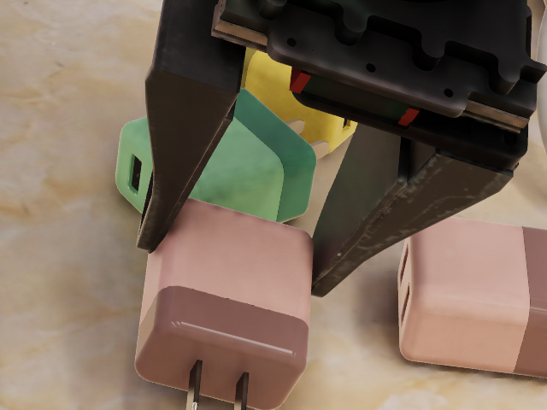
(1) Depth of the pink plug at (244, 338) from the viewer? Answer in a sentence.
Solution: It's 521 mm away.
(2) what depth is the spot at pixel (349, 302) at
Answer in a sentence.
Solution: That's 593 mm.
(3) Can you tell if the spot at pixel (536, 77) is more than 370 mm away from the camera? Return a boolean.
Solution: true
